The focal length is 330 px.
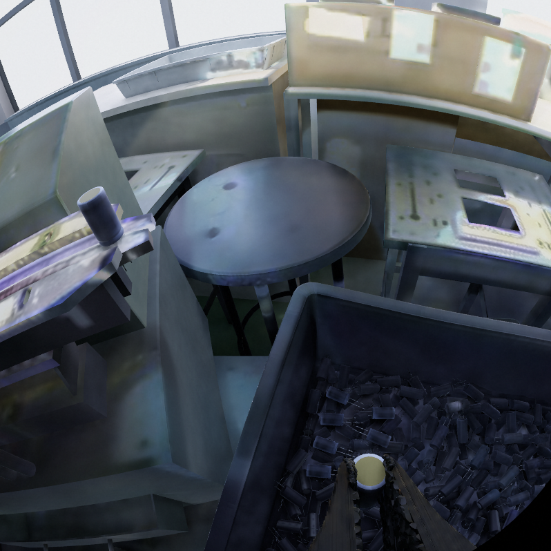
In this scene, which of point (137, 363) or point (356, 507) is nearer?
point (356, 507)

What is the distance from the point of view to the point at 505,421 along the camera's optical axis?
0.974ft

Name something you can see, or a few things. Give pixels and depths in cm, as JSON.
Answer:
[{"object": "rectangular stool", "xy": [419, 204], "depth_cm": 49.4}, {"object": "white tray", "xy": [217, 54], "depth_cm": 61.5}, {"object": "round stool", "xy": [254, 224], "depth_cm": 49.6}, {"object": "brown carton", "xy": [386, 48], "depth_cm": 50.1}]

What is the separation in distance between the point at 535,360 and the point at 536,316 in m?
0.267

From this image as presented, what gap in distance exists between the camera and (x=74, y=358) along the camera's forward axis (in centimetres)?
20.3

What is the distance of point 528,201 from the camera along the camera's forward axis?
48.5 cm

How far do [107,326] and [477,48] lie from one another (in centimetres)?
68.6

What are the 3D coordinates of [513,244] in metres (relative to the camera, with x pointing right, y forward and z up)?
(0.356, 0.415, 0.064)

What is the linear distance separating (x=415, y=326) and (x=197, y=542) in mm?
335

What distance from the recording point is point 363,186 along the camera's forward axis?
52.8 cm

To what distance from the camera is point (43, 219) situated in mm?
172

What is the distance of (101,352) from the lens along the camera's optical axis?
251mm

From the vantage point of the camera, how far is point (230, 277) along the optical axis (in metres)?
0.427

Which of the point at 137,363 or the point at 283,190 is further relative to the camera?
the point at 283,190

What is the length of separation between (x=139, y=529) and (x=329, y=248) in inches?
16.12

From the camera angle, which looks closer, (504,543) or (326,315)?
(504,543)

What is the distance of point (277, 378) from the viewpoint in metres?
0.258

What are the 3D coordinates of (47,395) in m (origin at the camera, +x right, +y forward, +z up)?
(-0.171, 0.195, -0.076)
